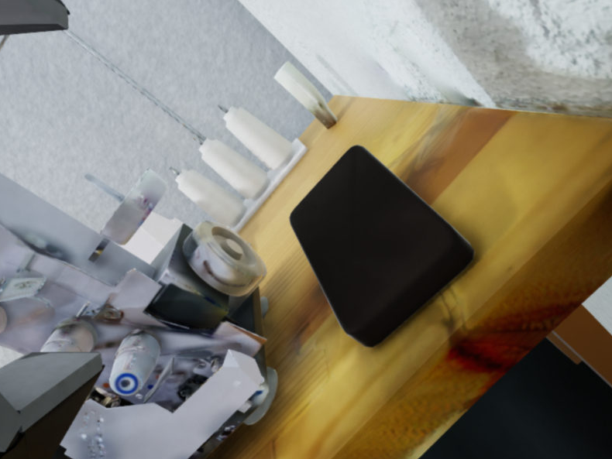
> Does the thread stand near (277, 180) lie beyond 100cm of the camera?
no
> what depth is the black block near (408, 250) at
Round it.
21cm
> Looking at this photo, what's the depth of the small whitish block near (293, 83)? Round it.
52cm
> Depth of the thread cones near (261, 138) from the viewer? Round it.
56cm
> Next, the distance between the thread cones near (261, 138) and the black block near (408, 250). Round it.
40cm
